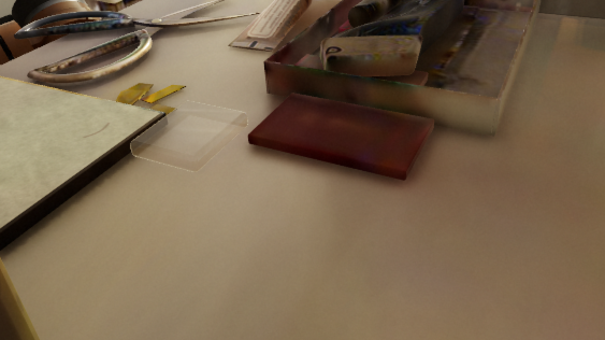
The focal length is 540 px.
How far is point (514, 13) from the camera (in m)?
0.44
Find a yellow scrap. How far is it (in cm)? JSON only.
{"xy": [137, 94], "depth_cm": 35.3}
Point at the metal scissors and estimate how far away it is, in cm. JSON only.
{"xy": [152, 24], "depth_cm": 45.1}
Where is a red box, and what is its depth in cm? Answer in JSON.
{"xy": [362, 147], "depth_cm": 27.6}
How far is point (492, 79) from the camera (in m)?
0.34
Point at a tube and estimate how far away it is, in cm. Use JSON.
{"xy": [284, 9], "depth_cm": 43.9}
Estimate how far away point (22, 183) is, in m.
0.26
